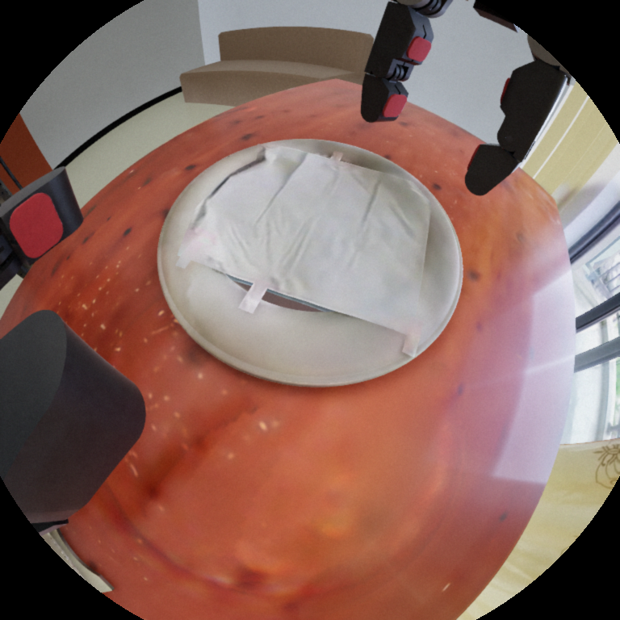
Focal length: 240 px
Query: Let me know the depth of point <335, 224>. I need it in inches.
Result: 6.4 inches.
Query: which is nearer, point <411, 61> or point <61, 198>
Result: Point <61, 198>.
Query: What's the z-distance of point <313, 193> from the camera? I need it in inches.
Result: 6.8 inches.
